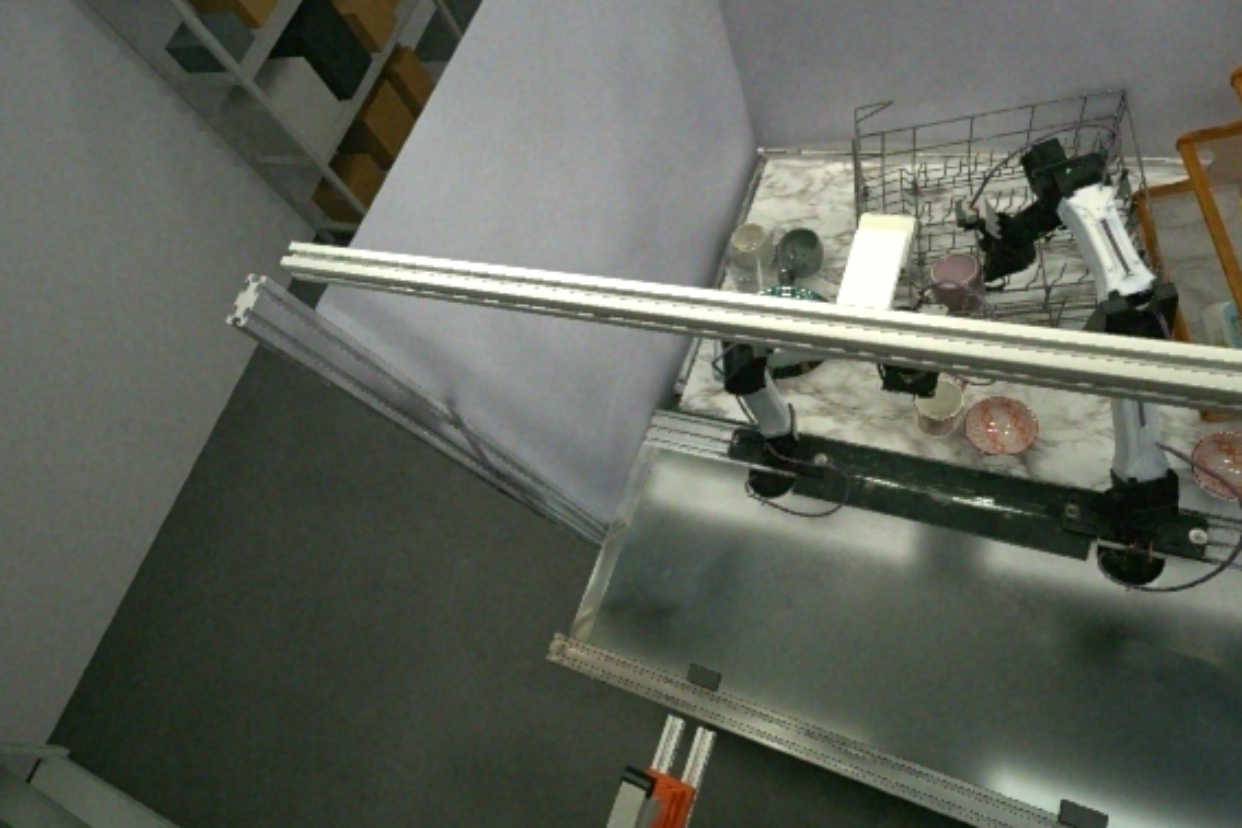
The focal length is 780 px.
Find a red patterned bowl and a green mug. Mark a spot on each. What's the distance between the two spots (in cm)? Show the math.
Red patterned bowl: pixel (1002, 439), depth ≈ 143.9 cm
Green mug: pixel (794, 266), depth ≈ 169.2 cm
Difference in the image plane ≈ 49.1 cm
Depth difference = 169.2 - 143.9 = 25.3 cm
Straight-line distance = sqrt(difference in the image plane^2 + depth difference^2) = sqrt(49.1^2 + 25.3^2) = 55.2 cm
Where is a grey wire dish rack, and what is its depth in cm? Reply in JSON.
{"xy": [864, 193], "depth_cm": 172.9}
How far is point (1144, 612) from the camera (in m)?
1.26
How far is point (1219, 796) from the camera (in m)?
1.13
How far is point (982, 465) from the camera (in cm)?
144.3
